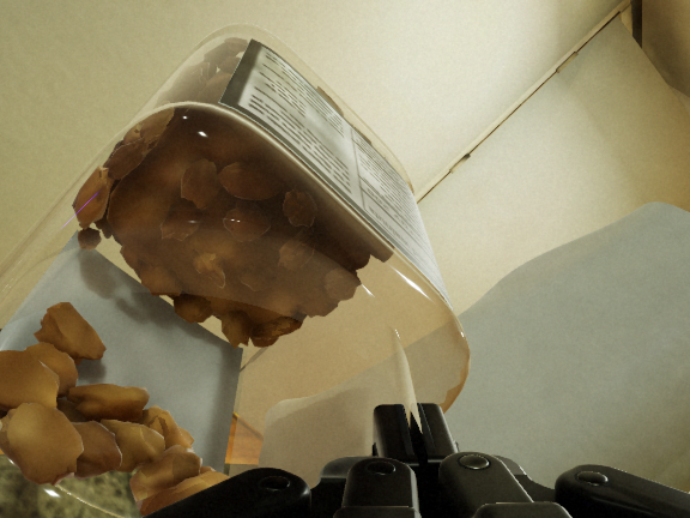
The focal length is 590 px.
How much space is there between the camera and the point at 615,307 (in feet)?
1.016

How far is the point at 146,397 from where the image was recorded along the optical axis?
195mm

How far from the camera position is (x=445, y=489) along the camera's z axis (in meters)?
0.098

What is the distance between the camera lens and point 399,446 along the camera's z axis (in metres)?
0.118

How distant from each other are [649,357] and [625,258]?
0.058 metres

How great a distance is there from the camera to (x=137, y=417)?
0.637ft

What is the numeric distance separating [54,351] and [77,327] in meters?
0.012

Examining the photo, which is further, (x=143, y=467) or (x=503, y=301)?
(x=503, y=301)

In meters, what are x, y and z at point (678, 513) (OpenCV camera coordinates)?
(0.049, 0.037, 0.085)

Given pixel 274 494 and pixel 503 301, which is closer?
pixel 274 494

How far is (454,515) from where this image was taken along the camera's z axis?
91 millimetres

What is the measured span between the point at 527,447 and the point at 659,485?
0.695 feet

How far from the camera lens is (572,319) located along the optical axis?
1.037 ft

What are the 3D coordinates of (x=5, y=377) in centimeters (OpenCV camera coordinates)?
(-9.2, 3.2, 16.2)

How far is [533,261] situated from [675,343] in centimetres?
11.1

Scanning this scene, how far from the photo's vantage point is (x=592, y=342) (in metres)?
0.306

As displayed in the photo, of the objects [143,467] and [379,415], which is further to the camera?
[143,467]
